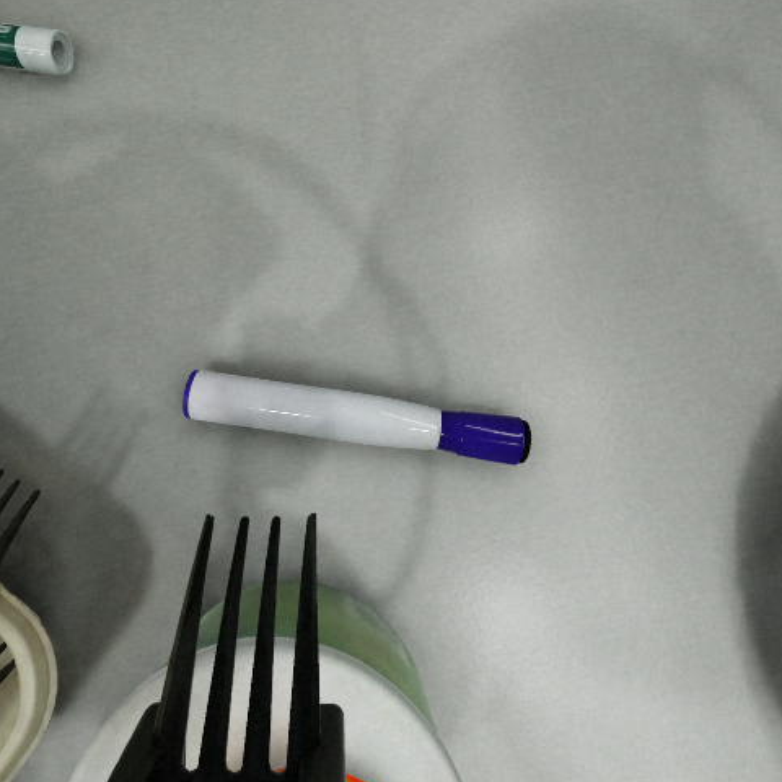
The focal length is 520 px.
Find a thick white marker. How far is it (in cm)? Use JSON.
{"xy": [295, 409], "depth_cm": 18.8}
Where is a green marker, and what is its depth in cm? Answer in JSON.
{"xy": [7, 46], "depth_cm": 22.1}
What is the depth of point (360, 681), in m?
0.13
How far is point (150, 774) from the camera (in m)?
0.08
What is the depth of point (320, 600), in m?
0.17
